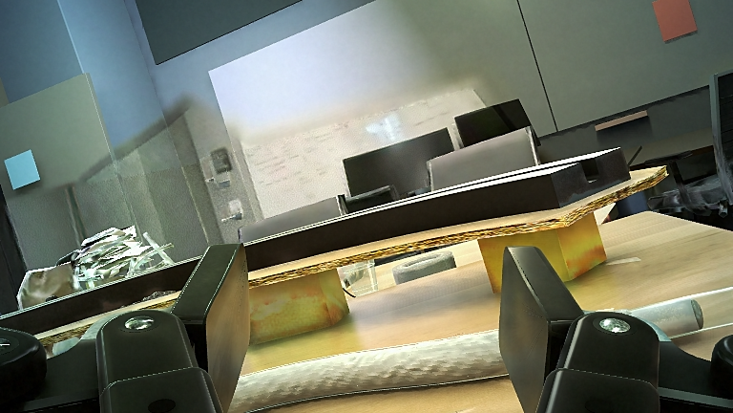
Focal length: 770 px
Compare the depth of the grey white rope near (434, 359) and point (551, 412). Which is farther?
grey white rope near (434, 359)

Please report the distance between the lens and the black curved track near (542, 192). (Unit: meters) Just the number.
0.41

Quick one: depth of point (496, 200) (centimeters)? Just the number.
44

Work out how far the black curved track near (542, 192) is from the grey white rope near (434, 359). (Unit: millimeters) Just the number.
144

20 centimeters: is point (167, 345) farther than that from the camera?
no

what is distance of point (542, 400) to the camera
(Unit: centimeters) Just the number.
8

